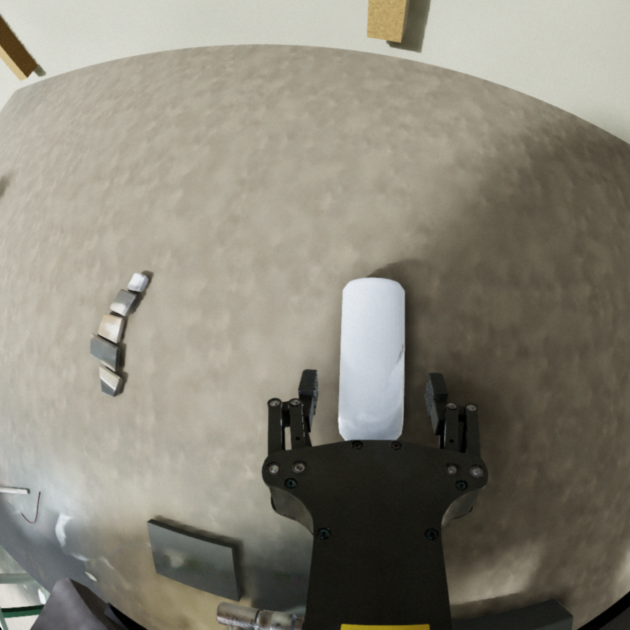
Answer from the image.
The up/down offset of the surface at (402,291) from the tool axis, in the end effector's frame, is 4.0 cm up.
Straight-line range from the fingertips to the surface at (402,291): 6.1 cm.
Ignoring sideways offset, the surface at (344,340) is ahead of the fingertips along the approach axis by 2.3 cm.
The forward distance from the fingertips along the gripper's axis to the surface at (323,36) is 32.1 cm.
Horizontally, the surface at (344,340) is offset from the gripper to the left.
